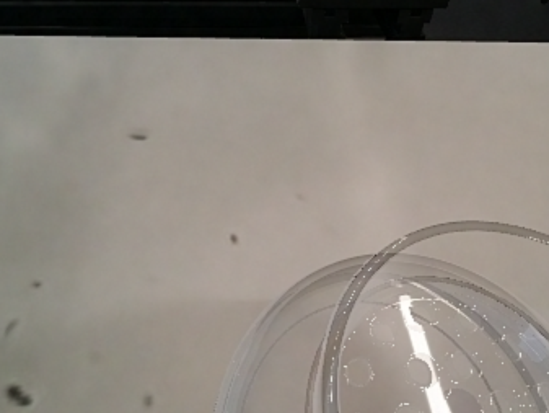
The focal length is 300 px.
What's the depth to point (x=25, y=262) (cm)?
about 12.9 cm
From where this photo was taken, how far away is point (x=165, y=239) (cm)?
about 13.1 cm
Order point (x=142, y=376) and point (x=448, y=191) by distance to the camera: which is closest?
point (x=142, y=376)
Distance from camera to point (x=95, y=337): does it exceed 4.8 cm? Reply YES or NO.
YES
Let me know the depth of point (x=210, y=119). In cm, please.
about 18.1 cm
